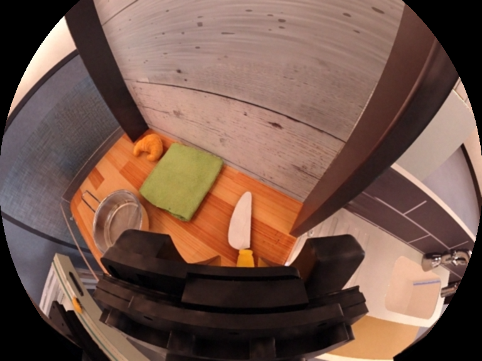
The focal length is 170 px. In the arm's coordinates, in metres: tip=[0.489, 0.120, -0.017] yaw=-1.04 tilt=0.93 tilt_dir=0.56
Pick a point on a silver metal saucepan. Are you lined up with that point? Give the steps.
Silver metal saucepan: at (113, 207)
Going straight down, the gripper lands at: (240, 260)
Offset right in the picture ≈ -0.202 m
Offset up in the picture ≈ 0.055 m
Picture right, in the arm's axes = (cos(yaw), sin(yaw)) = (cos(-1.04), sin(-1.04)) = (0.506, -0.862)
Picture up, in the arm's axes = (-sin(yaw), cos(yaw)) = (0.862, 0.506)
Move = offset right × picture right + offset up × picture up = -0.202 × (0.506, -0.862) + 0.055 × (0.862, 0.506) = (-0.055, 0.202) m
Target = tip + move = (0.489, 0.120) + (-0.055, 0.202) = (0.434, 0.322) m
Length of the move = √((-0.055)² + 0.202²) = 0.209 m
Lined up (within 0.02 m)? 0.209 ≥ 0.02, so no
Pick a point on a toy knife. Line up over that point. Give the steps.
Toy knife: at (240, 235)
Going straight down, the gripper lands at: (240, 260)
Offset right in the picture ≈ -0.002 m
Offset up in the picture ≈ 0.029 m
Picture right, in the arm's axes = (cos(yaw), sin(yaw)) = (cos(-1.04), sin(-1.04)) = (0.506, -0.862)
Picture up, in the arm's axes = (-sin(yaw), cos(yaw)) = (0.862, 0.506)
Move = offset right × picture right + offset up × picture up = -0.002 × (0.506, -0.862) + 0.029 × (0.862, 0.506) = (0.024, 0.016) m
Target = tip + move = (0.489, 0.120) + (0.024, 0.016) = (0.513, 0.136) m
Length of the move = √(0.024² + 0.016²) = 0.029 m
Lined up before the move (within 0.02 m)? 0.029 ≥ 0.02, so no
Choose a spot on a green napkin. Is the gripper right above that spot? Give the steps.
Green napkin: at (182, 192)
Going straight down, the gripper lands at: (240, 260)
Offset right in the picture ≈ -0.081 m
Offset up in the picture ≈ 0.085 m
Picture right, in the arm's axes = (cos(yaw), sin(yaw)) = (cos(-1.04), sin(-1.04)) = (0.506, -0.862)
Picture up, in the arm's axes = (-sin(yaw), cos(yaw)) = (0.862, 0.506)
Move = offset right × picture right + offset up × picture up = -0.081 × (0.506, -0.862) + 0.085 × (0.862, 0.506) = (0.032, 0.113) m
Target = tip + move = (0.489, 0.120) + (0.032, 0.113) = (0.521, 0.233) m
Length of the move = √(0.032² + 0.113²) = 0.117 m
Lined up (within 0.02 m)? 0.117 ≥ 0.02, so no
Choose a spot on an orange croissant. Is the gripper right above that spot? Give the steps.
Orange croissant: at (149, 143)
Going straight down, the gripper lands at: (240, 260)
Offset right in the picture ≈ -0.157 m
Offset up in the picture ≈ 0.167 m
Picture right, in the arm's axes = (cos(yaw), sin(yaw)) = (cos(-1.04), sin(-1.04)) = (0.506, -0.862)
Picture up, in the arm's axes = (-sin(yaw), cos(yaw)) = (0.862, 0.506)
Move = offset right × picture right + offset up × picture up = -0.157 × (0.506, -0.862) + 0.167 × (0.862, 0.506) = (0.065, 0.220) m
Target = tip + move = (0.489, 0.120) + (0.065, 0.220) = (0.554, 0.340) m
Length of the move = √(0.065² + 0.220²) = 0.229 m
Lined up (within 0.02 m)? 0.229 ≥ 0.02, so no
